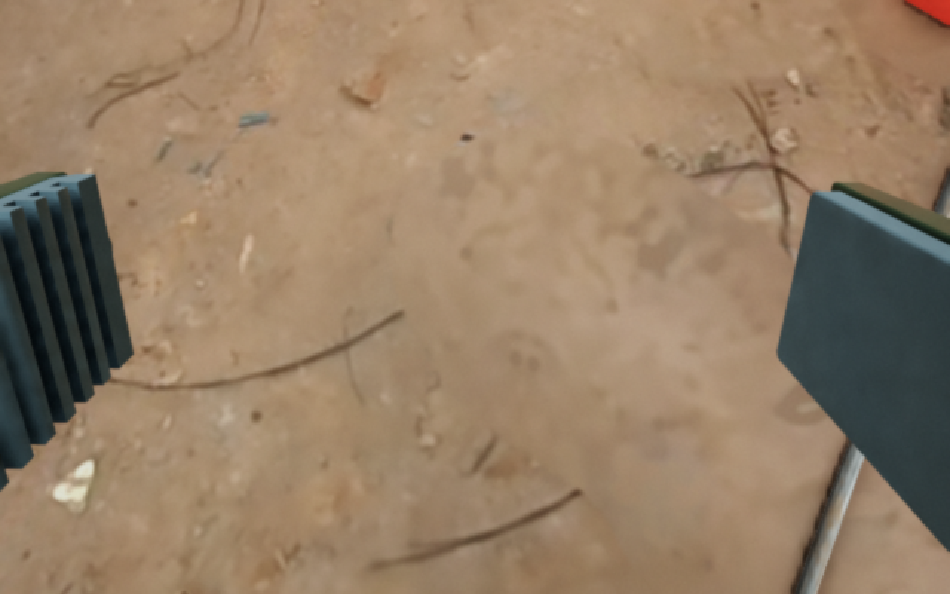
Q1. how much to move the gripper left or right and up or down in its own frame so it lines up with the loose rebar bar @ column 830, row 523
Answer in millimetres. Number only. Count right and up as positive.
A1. (167, -186)

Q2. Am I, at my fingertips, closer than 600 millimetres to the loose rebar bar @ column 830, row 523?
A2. yes

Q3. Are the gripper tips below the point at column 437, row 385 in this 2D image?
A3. no

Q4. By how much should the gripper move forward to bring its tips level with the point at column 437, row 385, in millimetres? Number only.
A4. 208

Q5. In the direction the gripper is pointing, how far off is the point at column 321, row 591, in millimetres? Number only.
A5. 151

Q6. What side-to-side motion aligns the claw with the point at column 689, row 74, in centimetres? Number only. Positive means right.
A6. 12

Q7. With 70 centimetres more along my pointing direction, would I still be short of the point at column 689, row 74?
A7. no

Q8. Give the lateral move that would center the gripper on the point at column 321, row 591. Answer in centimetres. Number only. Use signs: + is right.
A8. -7

